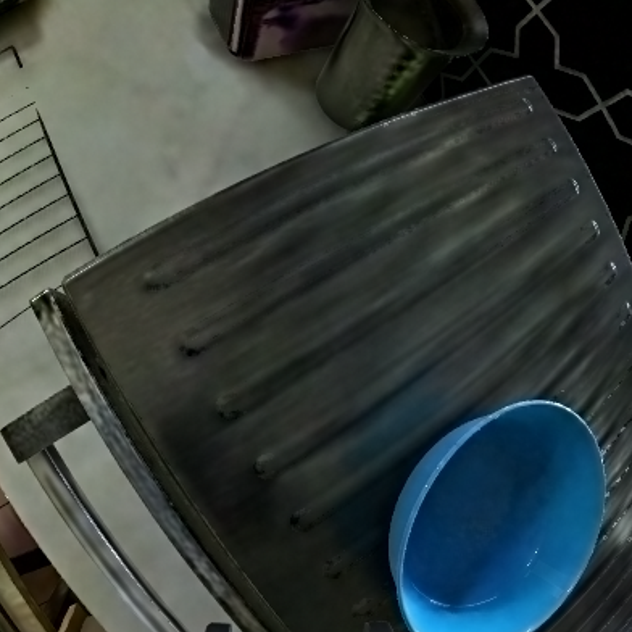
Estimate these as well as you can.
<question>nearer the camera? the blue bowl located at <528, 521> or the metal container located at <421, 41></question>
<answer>The blue bowl is closer to the camera.</answer>
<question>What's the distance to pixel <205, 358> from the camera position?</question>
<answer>I'd estimate 17 cm.</answer>
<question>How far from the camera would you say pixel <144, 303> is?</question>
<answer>Maybe 16 cm.</answer>
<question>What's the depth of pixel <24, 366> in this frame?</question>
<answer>That's 36 cm.</answer>
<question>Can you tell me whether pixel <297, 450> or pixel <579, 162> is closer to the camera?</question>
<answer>Pixel <297, 450>.</answer>
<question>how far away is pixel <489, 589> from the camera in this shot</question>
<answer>Maybe 18 cm.</answer>
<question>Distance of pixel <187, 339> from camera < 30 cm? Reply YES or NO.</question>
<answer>YES.</answer>
